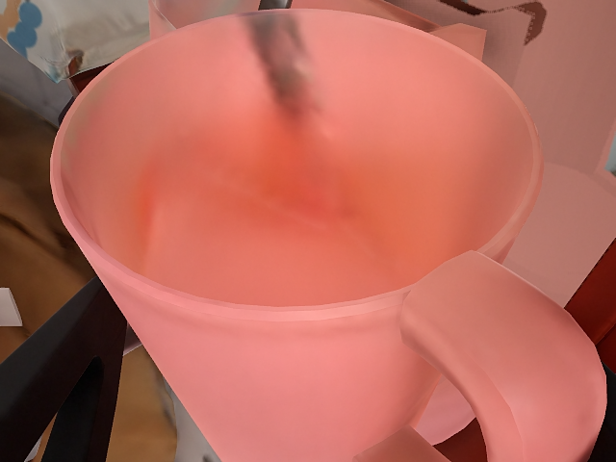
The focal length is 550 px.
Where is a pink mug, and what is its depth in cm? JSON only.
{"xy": [225, 173], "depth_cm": 14.2}
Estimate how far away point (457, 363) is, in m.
0.063
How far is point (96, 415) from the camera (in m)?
0.098
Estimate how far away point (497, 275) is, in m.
0.067
